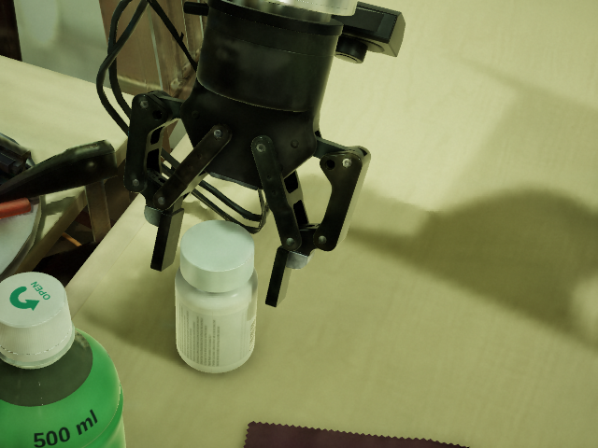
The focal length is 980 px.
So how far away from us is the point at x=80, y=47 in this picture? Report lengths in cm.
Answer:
192.5
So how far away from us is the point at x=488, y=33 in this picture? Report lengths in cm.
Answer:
95.3
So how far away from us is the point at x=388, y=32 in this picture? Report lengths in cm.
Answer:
59.3
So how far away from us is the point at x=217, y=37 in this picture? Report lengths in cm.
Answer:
52.9
